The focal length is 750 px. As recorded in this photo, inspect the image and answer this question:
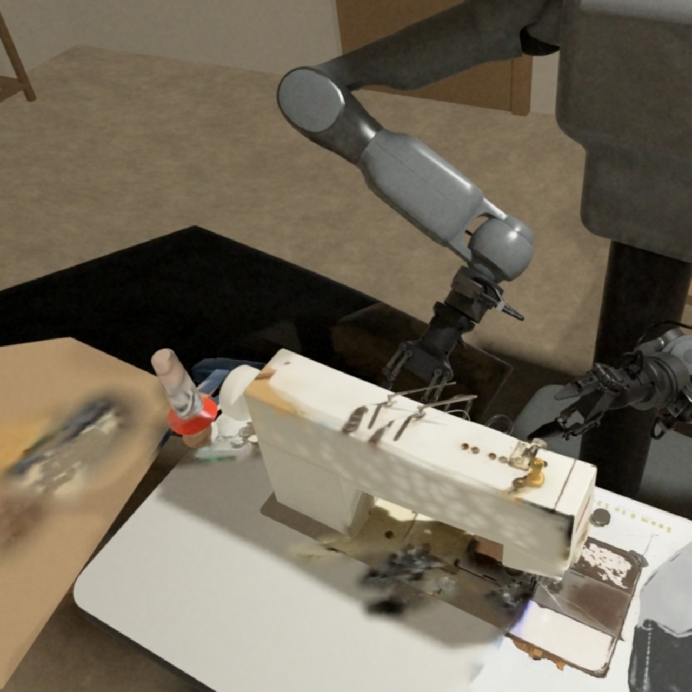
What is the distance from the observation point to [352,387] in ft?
3.185

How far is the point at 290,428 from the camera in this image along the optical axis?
98.2 cm

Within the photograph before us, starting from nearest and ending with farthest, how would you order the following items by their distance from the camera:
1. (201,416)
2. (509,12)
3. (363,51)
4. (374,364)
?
(509,12), (363,51), (201,416), (374,364)

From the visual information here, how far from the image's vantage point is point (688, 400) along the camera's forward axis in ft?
3.327

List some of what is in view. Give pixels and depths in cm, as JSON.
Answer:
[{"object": "cream sewing machine", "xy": [364, 440], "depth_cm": 91.0}]

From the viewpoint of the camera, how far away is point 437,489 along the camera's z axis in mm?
883

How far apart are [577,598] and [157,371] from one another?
664 millimetres

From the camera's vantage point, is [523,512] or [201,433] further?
[201,433]

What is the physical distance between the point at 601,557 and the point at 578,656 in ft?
0.478

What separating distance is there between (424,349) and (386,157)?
0.938 feet

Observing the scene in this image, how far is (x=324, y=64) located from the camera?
1.108m

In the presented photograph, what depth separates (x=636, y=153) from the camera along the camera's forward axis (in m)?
1.007

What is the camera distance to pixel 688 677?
88.2cm

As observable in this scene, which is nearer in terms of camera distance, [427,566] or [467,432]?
[467,432]

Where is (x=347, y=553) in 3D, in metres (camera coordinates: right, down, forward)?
(0.003, 0.294, 1.064)

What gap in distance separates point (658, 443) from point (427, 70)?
1.117m

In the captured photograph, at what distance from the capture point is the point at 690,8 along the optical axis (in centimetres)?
85.8

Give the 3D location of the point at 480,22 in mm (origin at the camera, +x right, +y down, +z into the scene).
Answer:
(183, -439, 1023)
